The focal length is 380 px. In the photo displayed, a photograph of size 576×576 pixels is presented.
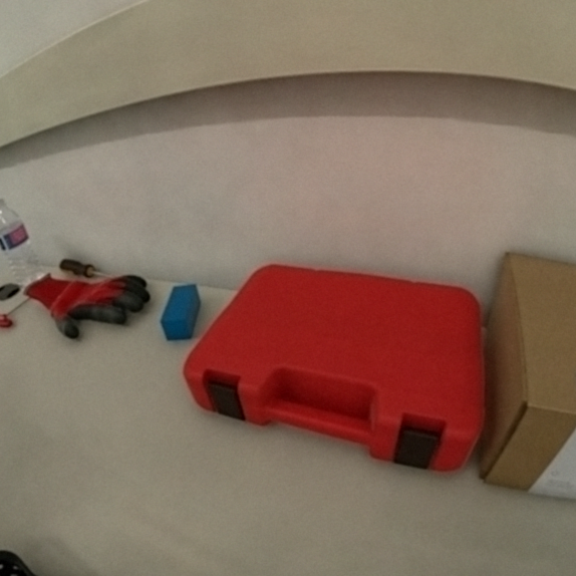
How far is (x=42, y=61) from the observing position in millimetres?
399

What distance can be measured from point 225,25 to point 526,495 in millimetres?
525

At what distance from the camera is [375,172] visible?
16.02 inches

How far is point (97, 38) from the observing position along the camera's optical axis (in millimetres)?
361

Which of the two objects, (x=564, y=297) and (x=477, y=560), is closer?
(x=477, y=560)

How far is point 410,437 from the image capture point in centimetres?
28.1

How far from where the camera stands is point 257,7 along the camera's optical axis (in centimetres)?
30.0

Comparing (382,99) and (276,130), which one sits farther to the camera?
(276,130)

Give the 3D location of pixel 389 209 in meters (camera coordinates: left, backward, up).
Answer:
(-0.119, -0.426, 0.091)

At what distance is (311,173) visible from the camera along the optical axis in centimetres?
43.5

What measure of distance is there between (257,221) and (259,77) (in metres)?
0.198

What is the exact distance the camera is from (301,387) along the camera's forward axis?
0.345 meters

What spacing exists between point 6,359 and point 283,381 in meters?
0.455

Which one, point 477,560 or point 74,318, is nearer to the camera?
point 477,560

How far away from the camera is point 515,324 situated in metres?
0.296

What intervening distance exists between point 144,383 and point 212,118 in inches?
13.24

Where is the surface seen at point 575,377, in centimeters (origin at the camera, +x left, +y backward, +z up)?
(-22.4, -23.1, -6.3)
